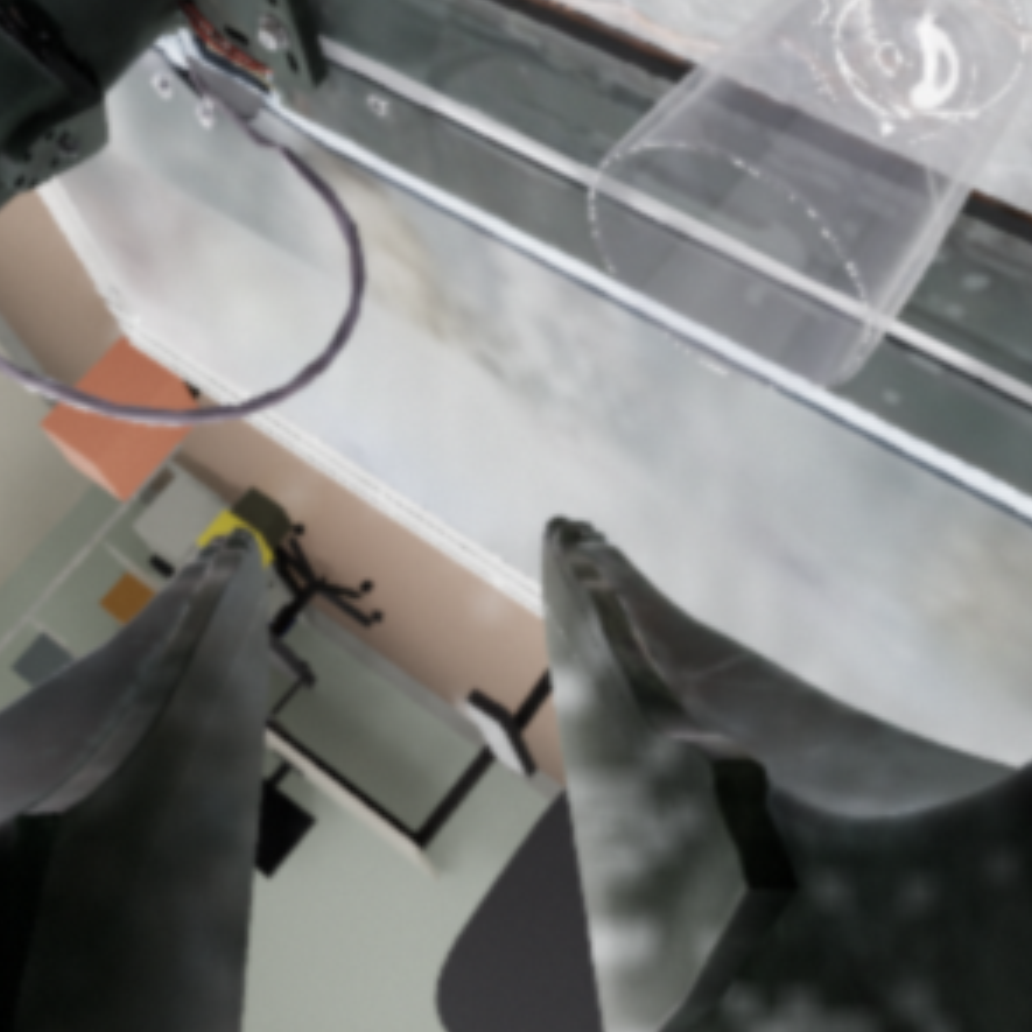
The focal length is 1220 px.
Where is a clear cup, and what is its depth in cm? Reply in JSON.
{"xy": [806, 267], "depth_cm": 34.8}
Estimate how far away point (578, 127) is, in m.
0.452
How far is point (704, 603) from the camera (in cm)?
73.4
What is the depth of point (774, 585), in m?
0.650
